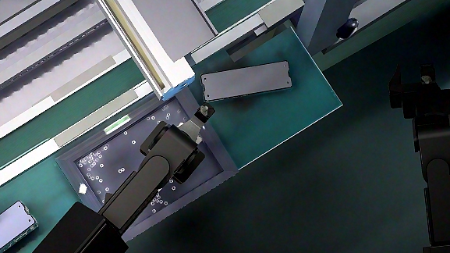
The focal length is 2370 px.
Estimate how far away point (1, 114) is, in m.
4.526
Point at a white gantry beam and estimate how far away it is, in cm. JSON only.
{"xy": [137, 24], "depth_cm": 408.9}
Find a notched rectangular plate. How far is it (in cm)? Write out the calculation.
Position in the image: (259, 83)
Edges: (204, 87), (289, 73)
Size in pixels = √((289 − 204)² + (87 − 73)²) = 86 px
Physical size ≈ 16.0 cm
Distance = focal length × physical size / size in pixels = 2370 × 16.0 / 86 = 440.9 cm
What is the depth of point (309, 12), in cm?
419.7
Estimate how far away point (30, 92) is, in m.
4.533
